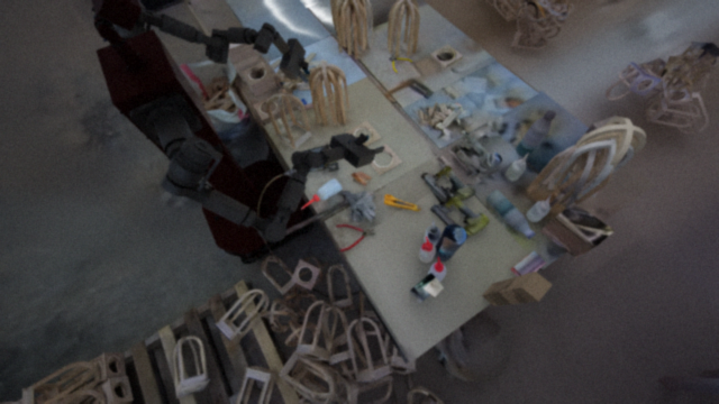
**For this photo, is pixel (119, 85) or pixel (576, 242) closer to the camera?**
pixel (119, 85)

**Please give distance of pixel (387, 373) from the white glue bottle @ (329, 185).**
~0.88 m

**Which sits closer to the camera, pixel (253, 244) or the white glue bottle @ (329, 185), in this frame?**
the white glue bottle @ (329, 185)

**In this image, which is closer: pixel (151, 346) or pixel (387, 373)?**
pixel (387, 373)

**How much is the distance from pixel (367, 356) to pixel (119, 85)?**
~1.32 m

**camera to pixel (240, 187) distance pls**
~1.45 m

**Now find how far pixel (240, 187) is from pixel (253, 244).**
~0.33 m

